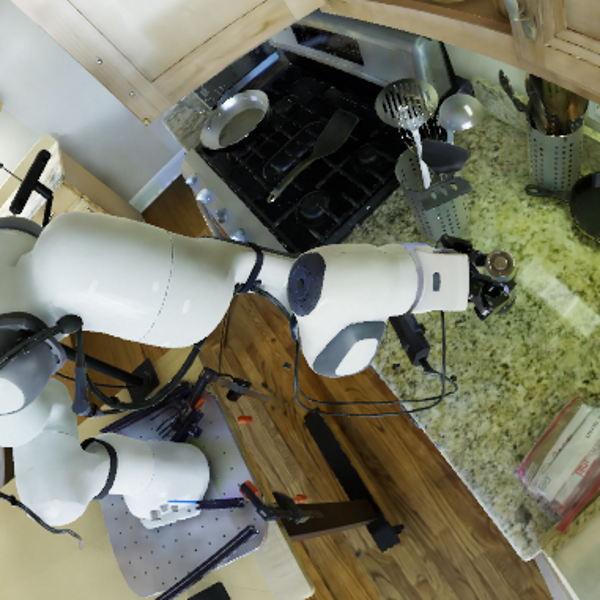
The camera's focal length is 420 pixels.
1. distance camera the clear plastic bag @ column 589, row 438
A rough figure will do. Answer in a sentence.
From the lens, the clear plastic bag @ column 589, row 438 is about 52 centimeters away.
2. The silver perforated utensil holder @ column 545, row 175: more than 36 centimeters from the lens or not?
Yes
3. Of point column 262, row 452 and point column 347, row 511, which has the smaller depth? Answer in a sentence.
Looking at point column 262, row 452 and point column 347, row 511, what sits nearer the lens is point column 347, row 511.
